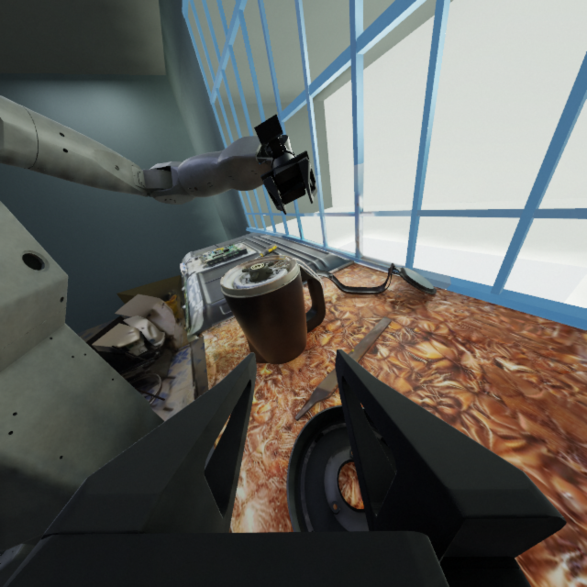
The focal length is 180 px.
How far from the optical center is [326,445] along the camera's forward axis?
0.251 metres

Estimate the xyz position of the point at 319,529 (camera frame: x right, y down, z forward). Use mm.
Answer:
(27, 248, 192)

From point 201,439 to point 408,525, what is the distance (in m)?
0.058

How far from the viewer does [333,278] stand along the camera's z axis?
0.552m

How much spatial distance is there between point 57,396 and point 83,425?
0.216 feet

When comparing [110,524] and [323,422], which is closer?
[110,524]

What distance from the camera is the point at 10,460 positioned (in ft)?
0.731

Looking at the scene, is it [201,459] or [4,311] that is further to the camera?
[4,311]

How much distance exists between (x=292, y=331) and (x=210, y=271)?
629 millimetres

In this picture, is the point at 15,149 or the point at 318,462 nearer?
the point at 318,462

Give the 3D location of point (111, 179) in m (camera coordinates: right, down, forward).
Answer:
(-0.480, -0.301, 0.482)

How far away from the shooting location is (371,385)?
6.9 cm

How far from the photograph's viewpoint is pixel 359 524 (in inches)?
7.37

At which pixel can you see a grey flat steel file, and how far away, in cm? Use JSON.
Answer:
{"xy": [320, 392], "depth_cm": 31.1}

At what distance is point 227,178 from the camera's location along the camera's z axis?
497 millimetres

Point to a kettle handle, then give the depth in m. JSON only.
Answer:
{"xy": [425, 284], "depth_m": 0.459}

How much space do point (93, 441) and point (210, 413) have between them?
457 mm

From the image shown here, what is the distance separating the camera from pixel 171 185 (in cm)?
58.3

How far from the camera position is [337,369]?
0.356 feet
